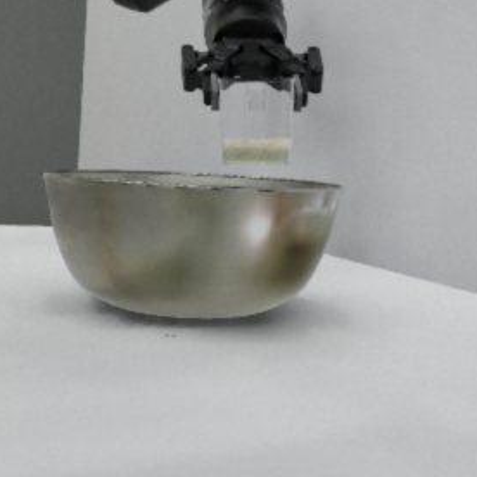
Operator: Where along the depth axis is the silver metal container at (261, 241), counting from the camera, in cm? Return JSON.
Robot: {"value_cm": 62.7}
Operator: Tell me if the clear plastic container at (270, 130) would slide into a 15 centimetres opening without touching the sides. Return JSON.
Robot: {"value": true}
